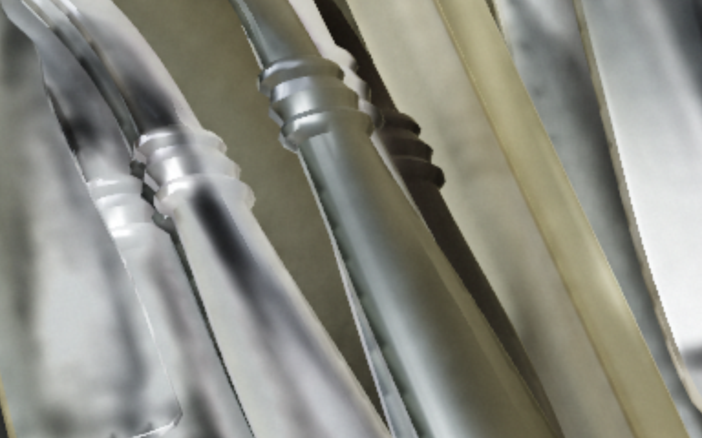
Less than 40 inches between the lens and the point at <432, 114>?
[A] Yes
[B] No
[A]

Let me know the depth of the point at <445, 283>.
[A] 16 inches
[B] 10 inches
[A]

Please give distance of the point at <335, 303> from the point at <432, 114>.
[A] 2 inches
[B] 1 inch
[B]

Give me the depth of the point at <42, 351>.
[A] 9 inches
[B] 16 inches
[B]

